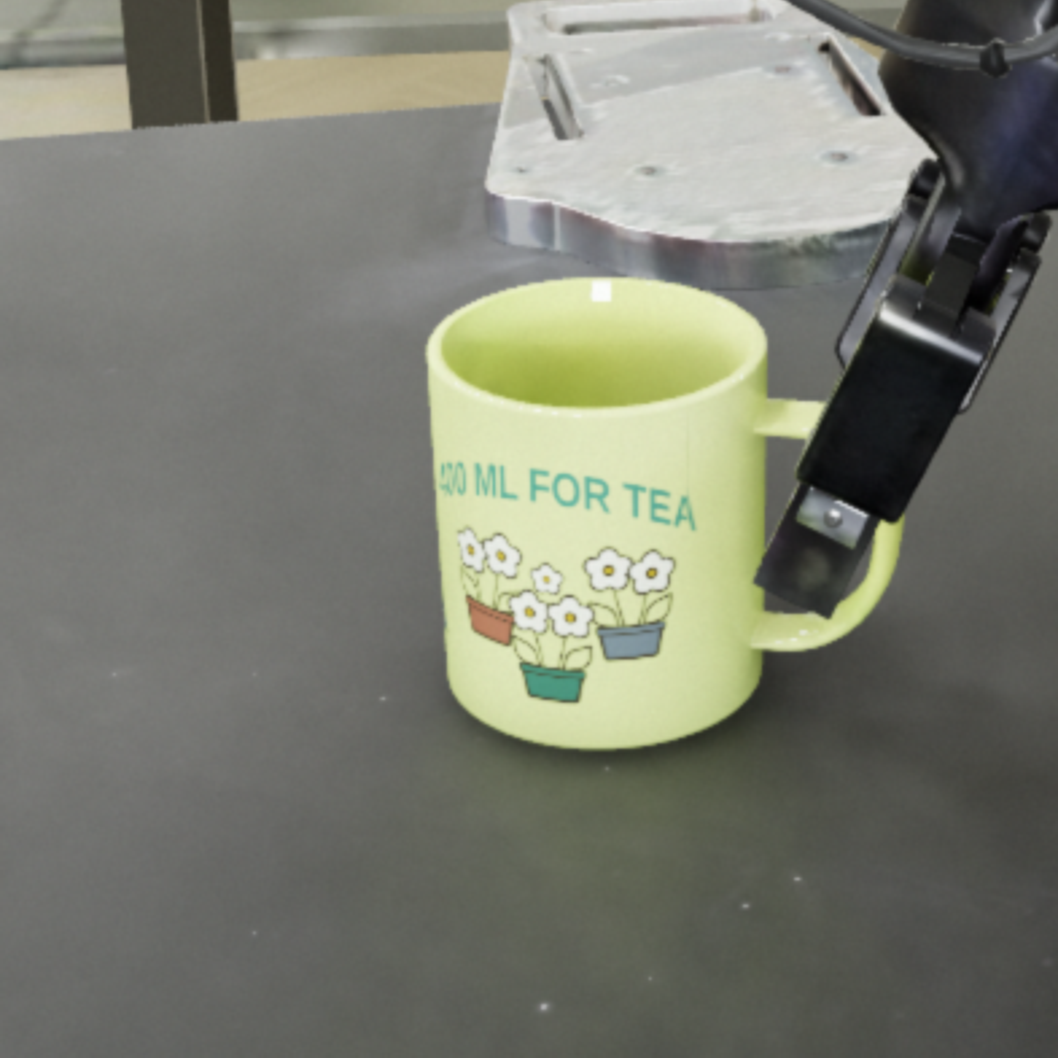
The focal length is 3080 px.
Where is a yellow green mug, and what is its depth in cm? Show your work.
Location: (663, 526)
Edge pixels: (654, 280), (684, 734)
Apparent span = √((684 - 654)² + (734 - 280)²) = 455 px
Real span ≈ 12.0 cm
Depth = focal length × real span / apparent span = 3080 × 12.0 / 455 = 81.2 cm
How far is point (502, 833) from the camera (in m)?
0.748
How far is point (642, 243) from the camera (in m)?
1.057
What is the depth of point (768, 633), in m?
0.796
